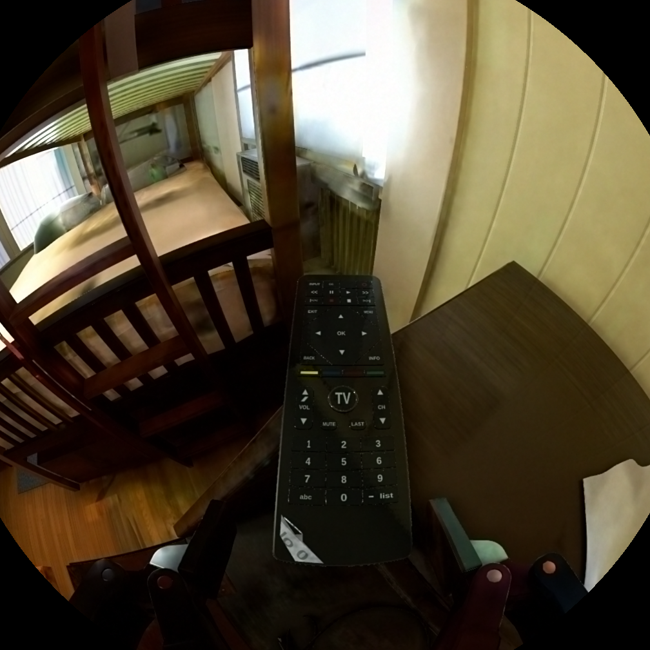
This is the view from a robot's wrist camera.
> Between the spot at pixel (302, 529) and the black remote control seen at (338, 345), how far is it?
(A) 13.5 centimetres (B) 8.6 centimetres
B
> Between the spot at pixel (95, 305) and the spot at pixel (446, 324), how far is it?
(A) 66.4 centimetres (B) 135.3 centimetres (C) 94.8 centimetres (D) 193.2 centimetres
A
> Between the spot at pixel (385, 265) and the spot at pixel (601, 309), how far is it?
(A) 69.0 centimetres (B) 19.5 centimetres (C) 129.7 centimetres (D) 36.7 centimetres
D
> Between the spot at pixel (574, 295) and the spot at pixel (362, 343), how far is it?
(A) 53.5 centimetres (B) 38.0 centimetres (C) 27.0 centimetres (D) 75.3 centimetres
C
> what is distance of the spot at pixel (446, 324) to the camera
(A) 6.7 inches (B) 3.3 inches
A
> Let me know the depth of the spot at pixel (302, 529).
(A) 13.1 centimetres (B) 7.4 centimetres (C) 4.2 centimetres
B
